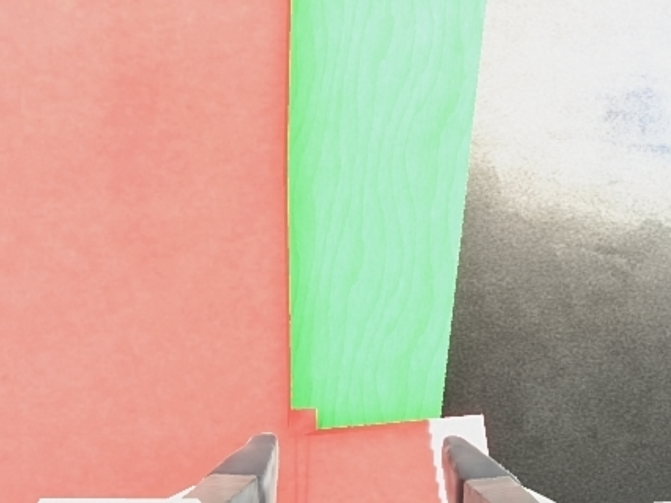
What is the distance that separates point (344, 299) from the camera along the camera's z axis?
0.271m

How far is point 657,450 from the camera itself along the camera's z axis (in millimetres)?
356

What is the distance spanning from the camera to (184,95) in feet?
0.851

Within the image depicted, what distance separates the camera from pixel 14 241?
0.259m

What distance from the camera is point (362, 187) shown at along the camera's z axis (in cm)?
26.9

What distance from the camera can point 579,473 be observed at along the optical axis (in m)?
0.355

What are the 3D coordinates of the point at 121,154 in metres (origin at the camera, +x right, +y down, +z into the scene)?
(-0.059, -0.027, 0.259)

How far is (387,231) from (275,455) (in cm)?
8.8

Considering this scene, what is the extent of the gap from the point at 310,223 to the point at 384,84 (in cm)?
4.5

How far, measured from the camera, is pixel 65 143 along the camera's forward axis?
0.258 metres

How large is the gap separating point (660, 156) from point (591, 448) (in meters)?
0.112

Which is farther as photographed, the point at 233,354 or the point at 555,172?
the point at 555,172

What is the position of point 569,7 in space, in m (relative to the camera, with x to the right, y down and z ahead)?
(0.085, -0.088, 0.341)

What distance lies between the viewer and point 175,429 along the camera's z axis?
0.873ft

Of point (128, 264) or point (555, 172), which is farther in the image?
point (555, 172)

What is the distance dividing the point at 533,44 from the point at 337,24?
0.343 feet
